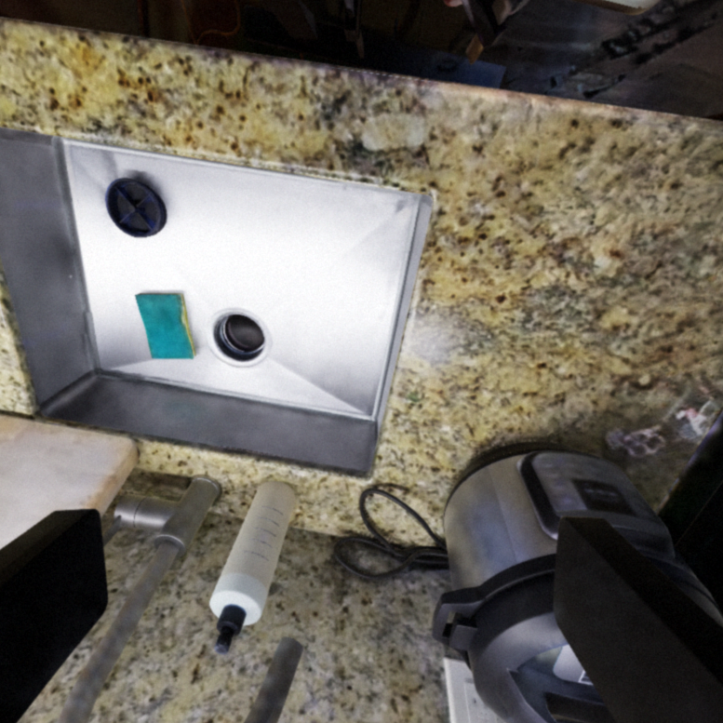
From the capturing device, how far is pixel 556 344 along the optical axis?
45.4 cm

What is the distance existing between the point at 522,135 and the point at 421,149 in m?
0.09

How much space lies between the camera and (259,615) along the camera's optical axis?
0.43 metres

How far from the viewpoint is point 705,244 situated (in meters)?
0.40

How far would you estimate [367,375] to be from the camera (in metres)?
0.66

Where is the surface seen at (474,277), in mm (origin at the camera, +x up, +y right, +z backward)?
(94, 123, -427)

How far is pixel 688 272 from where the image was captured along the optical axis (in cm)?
41.1

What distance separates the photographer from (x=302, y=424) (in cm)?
66.1

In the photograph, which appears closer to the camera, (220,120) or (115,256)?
(220,120)

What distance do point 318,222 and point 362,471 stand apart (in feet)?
1.24

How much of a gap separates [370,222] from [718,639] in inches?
22.17

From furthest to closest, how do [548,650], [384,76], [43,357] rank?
[43,357] → [384,76] → [548,650]

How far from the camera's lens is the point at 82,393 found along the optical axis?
644 millimetres

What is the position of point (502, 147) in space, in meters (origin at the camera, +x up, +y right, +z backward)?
(0.208, 0.135, -0.372)

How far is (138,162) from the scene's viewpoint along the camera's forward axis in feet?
1.76

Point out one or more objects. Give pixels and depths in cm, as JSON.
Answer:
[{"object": "faucet", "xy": [196, 502], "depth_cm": 54.1}, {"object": "white bottle", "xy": [238, 578], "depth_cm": 43.0}, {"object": "black sink stopper", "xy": [129, 211], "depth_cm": 54.5}]

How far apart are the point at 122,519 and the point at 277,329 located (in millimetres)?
356

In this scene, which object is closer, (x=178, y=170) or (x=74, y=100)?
(x=74, y=100)
